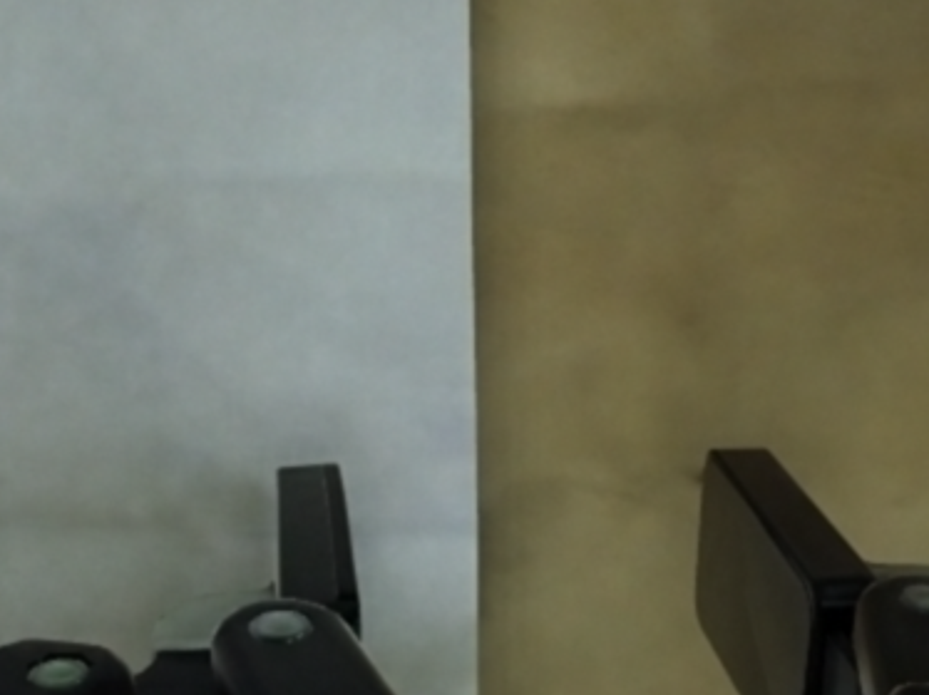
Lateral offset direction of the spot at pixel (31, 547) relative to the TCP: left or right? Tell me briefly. Left, I think.
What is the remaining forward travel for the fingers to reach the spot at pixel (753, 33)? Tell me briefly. Approximately 3.0 cm.
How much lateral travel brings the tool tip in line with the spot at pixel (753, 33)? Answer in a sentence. My estimate is 3.1 cm right.
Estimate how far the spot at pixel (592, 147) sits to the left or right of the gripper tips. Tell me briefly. Should be 1.2 cm right.
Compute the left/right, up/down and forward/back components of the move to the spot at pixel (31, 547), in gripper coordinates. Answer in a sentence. Shift 5.9 cm left, 1.2 cm down and 2.2 cm forward.
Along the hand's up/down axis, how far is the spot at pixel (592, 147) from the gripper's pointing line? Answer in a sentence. Nudge it 3.7 cm up.
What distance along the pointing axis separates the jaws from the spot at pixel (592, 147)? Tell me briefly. Approximately 3.0 cm.
